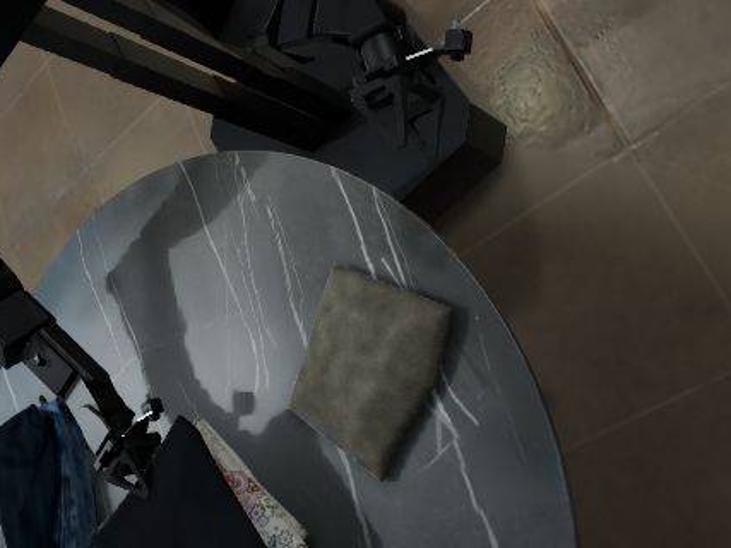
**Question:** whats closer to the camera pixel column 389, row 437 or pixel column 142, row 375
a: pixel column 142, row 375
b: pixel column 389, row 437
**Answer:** b

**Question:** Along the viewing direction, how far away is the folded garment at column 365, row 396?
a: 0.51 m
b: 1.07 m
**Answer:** b

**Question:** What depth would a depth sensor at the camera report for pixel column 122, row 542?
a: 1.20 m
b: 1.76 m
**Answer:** a

